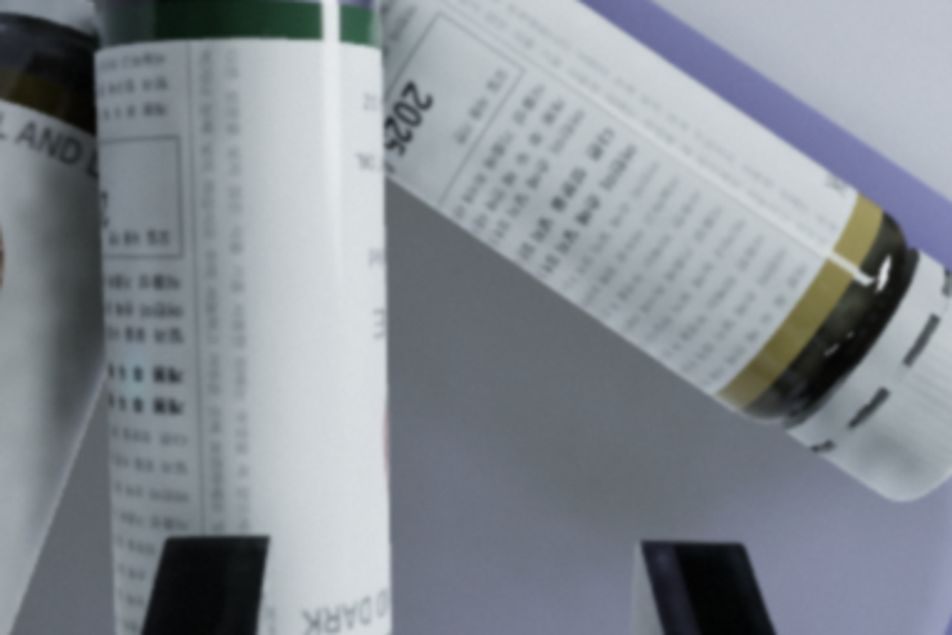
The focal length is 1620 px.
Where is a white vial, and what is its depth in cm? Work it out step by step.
Pixel: (710, 199)
Endpoints: (543, 282), (684, 74)
Apparent size = √((684 − 543)² + (282 − 74)²) = 251 px
Real size ≈ 2.3 cm
Depth = focal length × real size / apparent size = 1620 × 2.3 / 251 = 14.8 cm
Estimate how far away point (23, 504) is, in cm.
13.9
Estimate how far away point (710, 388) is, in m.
0.15
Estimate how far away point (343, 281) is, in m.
0.13
